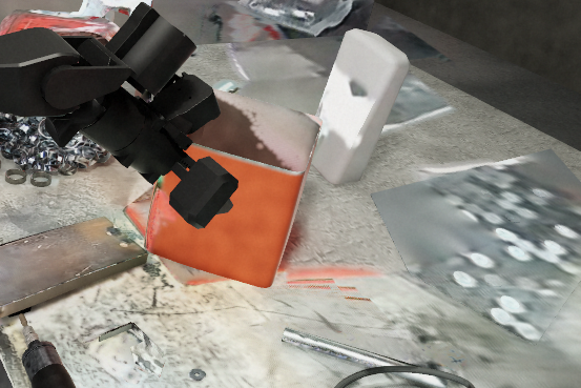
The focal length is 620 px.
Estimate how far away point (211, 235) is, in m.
0.988
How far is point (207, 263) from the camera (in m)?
1.016
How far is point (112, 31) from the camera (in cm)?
124.0
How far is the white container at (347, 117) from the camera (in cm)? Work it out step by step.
True span ~ 33.2 cm
Opposite edges: (322, 175), (383, 37)
Span in the image = sqrt((383 - 322)**2 + (175 - 37)**2) = 151 px
Distance = focal length * true span / span in the image = 620 * 33.2 / 151 = 136.3 cm
